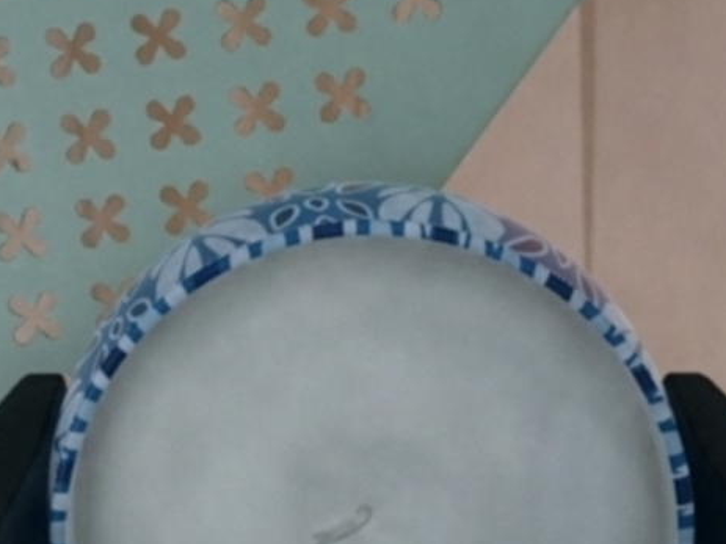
Q1. Guess how far the spot at pixel (406, 5) is from the lens. Use cm.
A1. approximately 33 cm

Q2. distance camera the pale green shelf seen at (436, 83)
Use cm.
A2. approximately 18 cm

Q3. What is the Euclidean distance between the pale green shelf seen at (436, 83) and the spot at pixel (364, 33) in cm?
A3. approximately 1 cm

Q4. Checking: how far is the spot at pixel (602, 77) from the spot at pixel (311, 215) in cm?
A4. approximately 23 cm

Q5. Please give distance of the spot at pixel (519, 369) from the spot at pixel (3, 317). Use cm.
A5. approximately 8 cm

Q6. Looking at this photo, would you say the spot at pixel (602, 77) is nearer to the camera than the spot at pixel (275, 358)?
A6. no

